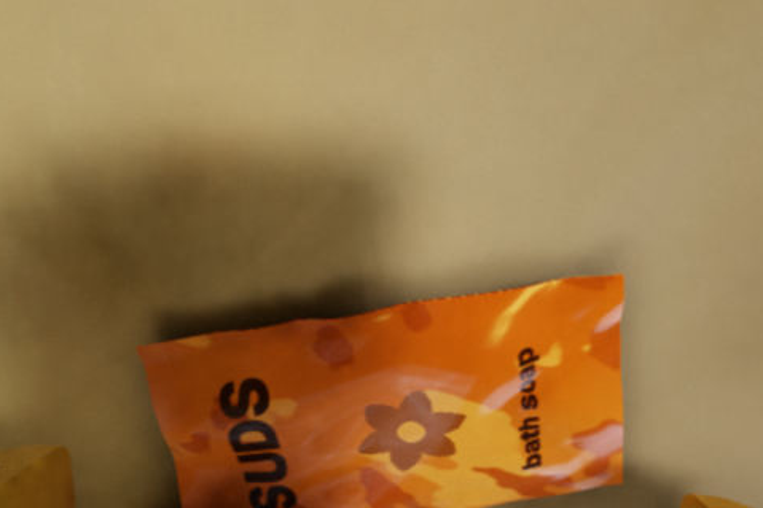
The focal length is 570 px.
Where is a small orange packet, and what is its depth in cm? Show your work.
Location: (518, 367)
Endpoints: (169, 448), (620, 378)
Size in pixels = √((620 - 169)² + (448 - 378)²) = 456 px
Actual size ≈ 7.9 cm
Distance = focal length · actual size / size in pixels = 570 · 7.9 / 456 = 9.9 cm
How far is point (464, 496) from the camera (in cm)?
10.0
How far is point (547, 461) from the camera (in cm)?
9.7
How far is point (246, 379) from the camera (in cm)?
9.6
